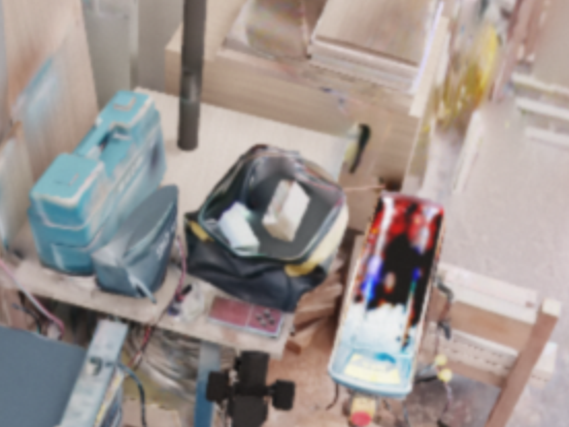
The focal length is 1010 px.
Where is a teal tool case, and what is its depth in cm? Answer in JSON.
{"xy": [64, 205], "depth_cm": 215.8}
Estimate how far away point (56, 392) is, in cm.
201.2
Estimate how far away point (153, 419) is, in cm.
283.2
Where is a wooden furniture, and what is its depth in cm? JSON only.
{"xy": [512, 306], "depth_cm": 253.4}
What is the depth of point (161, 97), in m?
2.844
